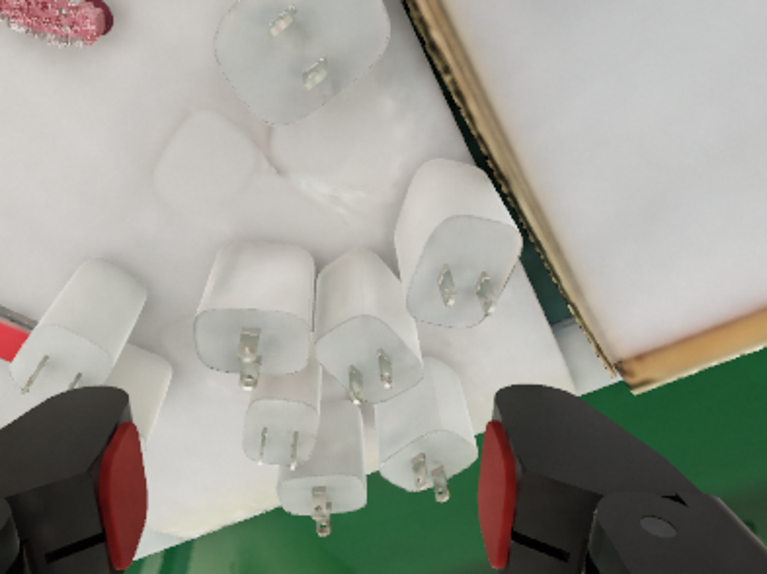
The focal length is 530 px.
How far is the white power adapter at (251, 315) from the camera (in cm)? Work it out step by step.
Physical size ~ 3.9 cm
Endpoints: (197, 312), (312, 319)
Apparent size = sqrt((312 - 197)**2 + (319 - 312)**2) = 115 px
Depth = focal length * physical size / apparent size = 530 * 3.9 / 115 = 18.0 cm
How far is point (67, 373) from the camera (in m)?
0.20
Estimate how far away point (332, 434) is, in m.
0.25
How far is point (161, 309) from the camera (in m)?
0.23
